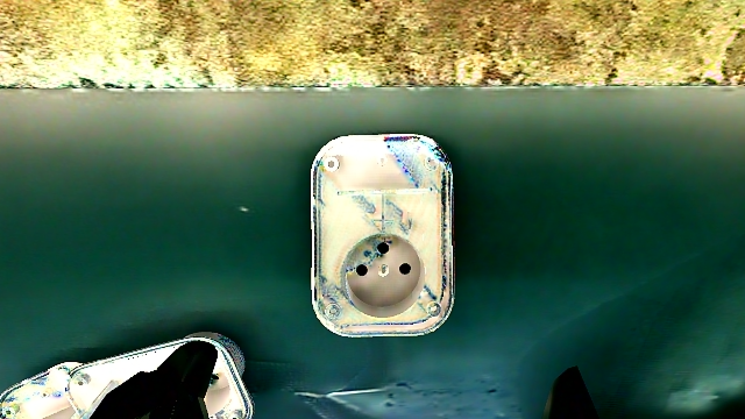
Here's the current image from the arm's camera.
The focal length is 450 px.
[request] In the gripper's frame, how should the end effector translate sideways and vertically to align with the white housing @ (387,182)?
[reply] Right: 0.3 cm, up: 2.1 cm.
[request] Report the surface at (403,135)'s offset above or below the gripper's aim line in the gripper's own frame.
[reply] Up: 3.8 cm.
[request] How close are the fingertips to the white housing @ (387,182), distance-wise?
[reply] 7.8 cm.
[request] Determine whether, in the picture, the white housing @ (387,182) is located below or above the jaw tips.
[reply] Above.
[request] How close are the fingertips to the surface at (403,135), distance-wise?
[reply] 9.2 cm.
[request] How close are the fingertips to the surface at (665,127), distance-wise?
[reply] 15.1 cm.
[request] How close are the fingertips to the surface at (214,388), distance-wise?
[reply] 14.1 cm.
